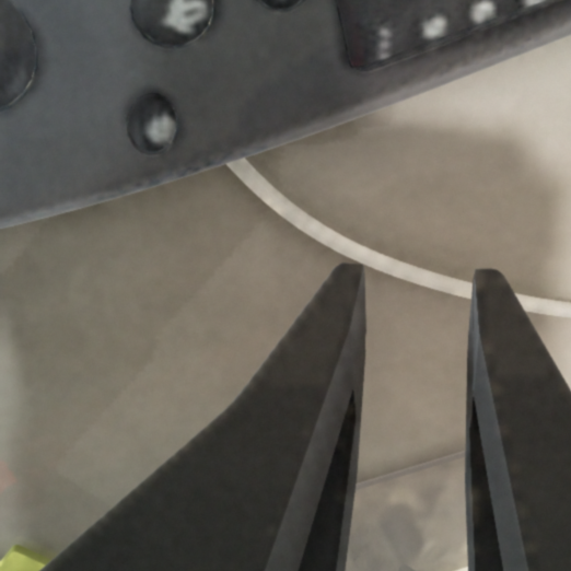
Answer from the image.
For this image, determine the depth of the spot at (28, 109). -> About 0.124 metres.
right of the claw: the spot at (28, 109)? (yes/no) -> No.
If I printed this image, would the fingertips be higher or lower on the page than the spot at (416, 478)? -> Higher.
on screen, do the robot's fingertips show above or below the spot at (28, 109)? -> Below.
